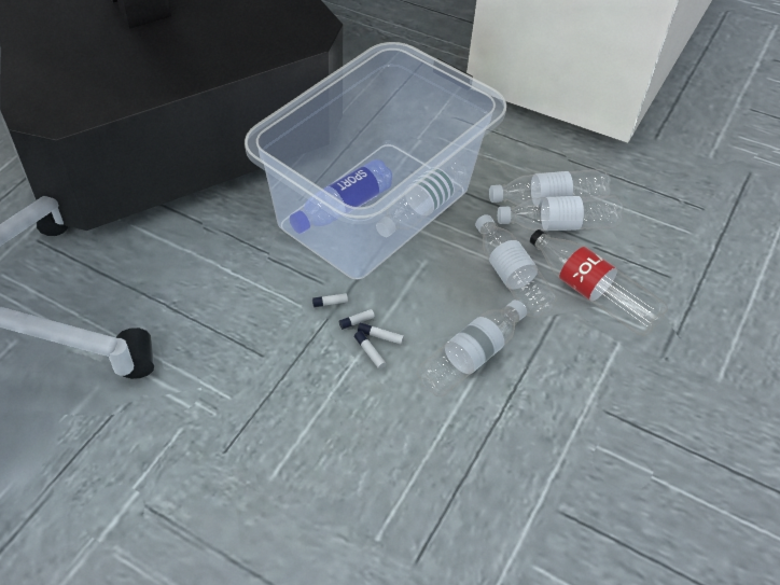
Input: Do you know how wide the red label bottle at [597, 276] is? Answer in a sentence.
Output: I'd say 0.07 meters.
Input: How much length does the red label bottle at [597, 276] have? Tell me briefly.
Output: About 0.24 meters.
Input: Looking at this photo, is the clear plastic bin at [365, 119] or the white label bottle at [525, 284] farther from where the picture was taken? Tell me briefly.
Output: the clear plastic bin
